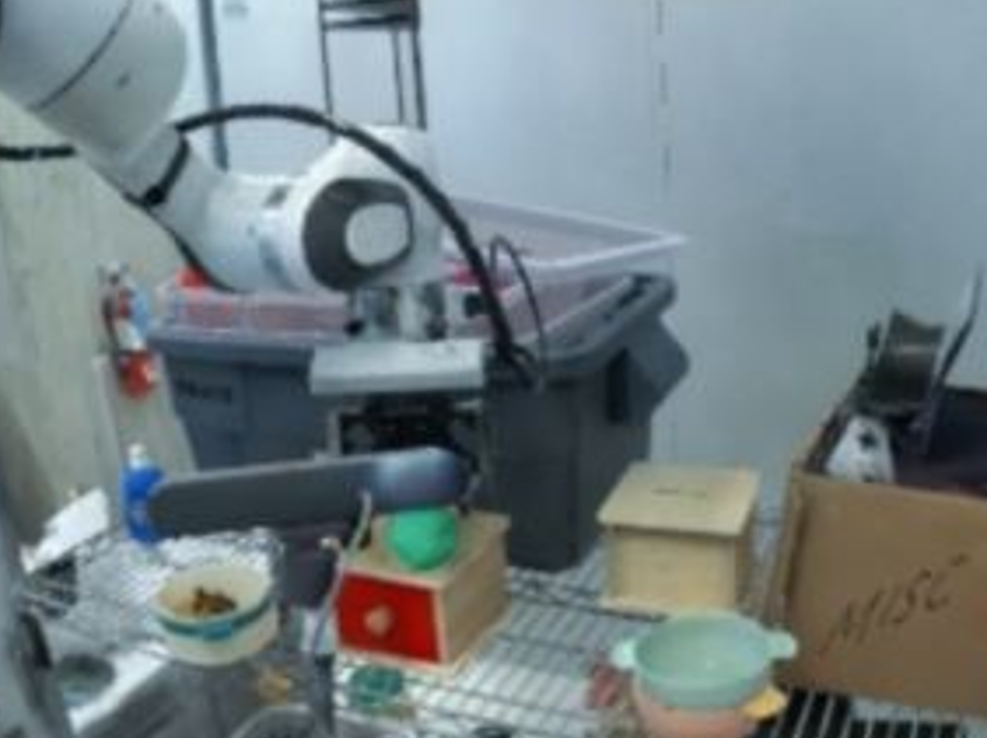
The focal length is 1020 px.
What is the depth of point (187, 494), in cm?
49.5
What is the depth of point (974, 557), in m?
0.772
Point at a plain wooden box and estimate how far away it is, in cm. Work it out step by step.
Position in the image: (666, 512)
Edges: (606, 536), (752, 542)
Span in the image = sqrt((752 - 606)^2 + (542 - 536)^2) = 146 px
Physical span: about 15.5 cm
Depth = focal length * physical span / span in the image = 1020 * 15.5 / 146 = 108.3 cm
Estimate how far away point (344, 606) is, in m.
0.978
